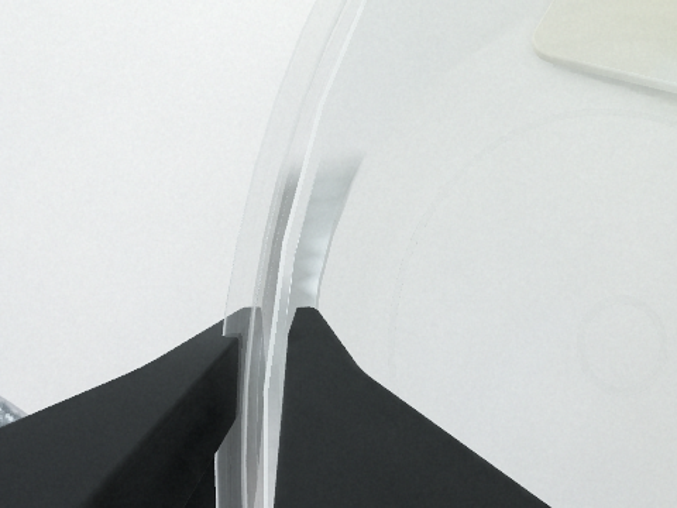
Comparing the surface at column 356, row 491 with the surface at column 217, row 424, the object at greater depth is the surface at column 217, row 424.
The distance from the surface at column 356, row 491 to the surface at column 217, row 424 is 3.1 centimetres.
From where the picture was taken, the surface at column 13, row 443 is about 4.1 centimetres away.
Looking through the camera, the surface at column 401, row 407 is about 4.8 centimetres away.
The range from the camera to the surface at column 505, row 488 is 3.5 centimetres.
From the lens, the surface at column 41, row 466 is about 3.7 centimetres away.
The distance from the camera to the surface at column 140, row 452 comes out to 4.0 centimetres.
